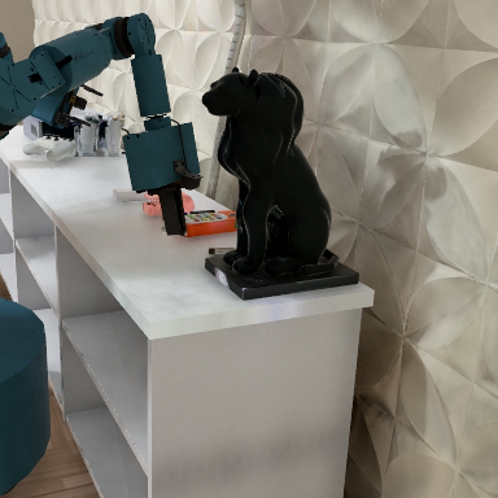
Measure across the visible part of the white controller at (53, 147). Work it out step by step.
Real size ≈ 13.4 cm
Opposite edges: (32, 142), (76, 154)
Size in the image = sqrt((76 - 32)^2 + (154 - 142)^2) = 46 px
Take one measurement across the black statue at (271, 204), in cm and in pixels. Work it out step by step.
Real size ≈ 30.6 cm
Opposite edges: (252, 70), (285, 294)
Size in the image = sqrt((285 - 252)^2 + (294 - 70)^2) = 226 px
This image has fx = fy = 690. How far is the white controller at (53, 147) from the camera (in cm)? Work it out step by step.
Distance = focal length * real size / size in the image = 690 * 13.4 / 46 = 201.0 cm
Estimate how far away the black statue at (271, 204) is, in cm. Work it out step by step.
Distance = focal length * real size / size in the image = 690 * 30.6 / 226 = 93.4 cm
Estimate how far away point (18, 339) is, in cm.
139.5
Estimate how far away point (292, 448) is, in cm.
103.8
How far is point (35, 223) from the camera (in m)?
2.014
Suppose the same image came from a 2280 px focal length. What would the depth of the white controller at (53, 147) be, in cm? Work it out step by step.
Distance = focal length * real size / size in the image = 2280 * 13.4 / 46 = 664.2 cm
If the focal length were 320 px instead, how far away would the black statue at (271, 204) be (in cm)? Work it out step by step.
Distance = focal length * real size / size in the image = 320 * 30.6 / 226 = 43.3 cm
